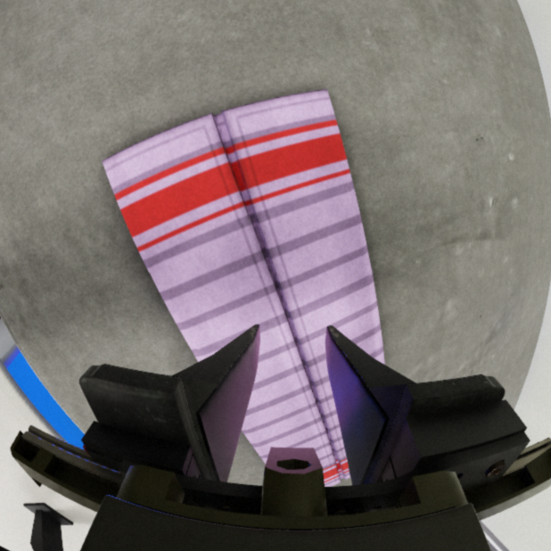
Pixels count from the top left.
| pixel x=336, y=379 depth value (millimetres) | 103 |
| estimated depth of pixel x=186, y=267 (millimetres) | 182 |
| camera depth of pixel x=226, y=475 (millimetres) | 79 |
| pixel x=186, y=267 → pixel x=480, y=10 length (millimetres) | 462 |
